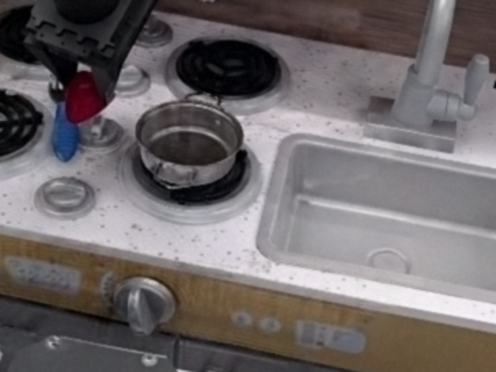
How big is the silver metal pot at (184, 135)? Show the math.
Real size ≈ 9.8 cm
Edge pixels: (142, 158), (239, 123)
Size in pixels = √((239 - 142)² + (158 - 123)²) = 103 px
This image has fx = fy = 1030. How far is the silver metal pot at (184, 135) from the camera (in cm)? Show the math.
Depth = focal length × real size / size in pixels = 1030 × 9.8 / 103 = 98.0 cm
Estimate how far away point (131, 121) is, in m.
1.029
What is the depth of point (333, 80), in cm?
112.3
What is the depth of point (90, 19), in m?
0.845
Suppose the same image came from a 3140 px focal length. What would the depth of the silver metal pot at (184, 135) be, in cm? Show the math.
Depth = focal length × real size / size in pixels = 3140 × 9.8 / 103 = 298.8 cm
